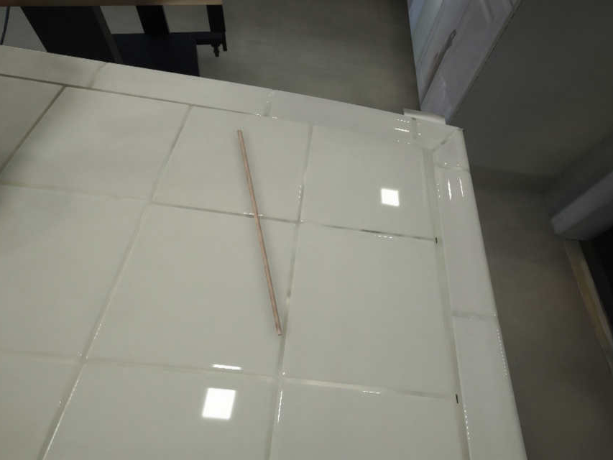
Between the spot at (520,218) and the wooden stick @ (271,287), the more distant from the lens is the spot at (520,218).
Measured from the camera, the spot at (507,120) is 123.8 centimeters away.
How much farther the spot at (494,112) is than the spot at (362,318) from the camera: 99.1 centimeters.
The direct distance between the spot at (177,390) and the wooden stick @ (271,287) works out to 7.9 centimeters.
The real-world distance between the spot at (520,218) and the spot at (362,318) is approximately 154.4 centimeters.
